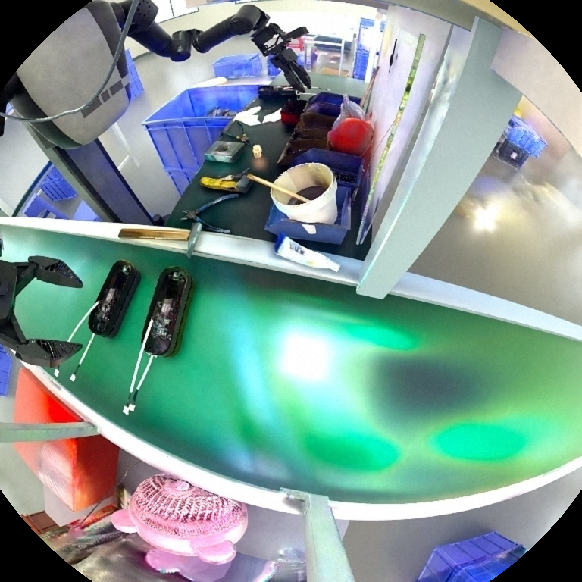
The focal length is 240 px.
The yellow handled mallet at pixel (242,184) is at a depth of 57.6 cm.
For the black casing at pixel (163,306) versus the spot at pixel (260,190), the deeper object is the spot at pixel (260,190).
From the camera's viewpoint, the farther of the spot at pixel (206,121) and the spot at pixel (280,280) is the spot at pixel (206,121).
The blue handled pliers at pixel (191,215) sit 56.1 cm from the camera.
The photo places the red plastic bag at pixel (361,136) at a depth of 49.9 cm.
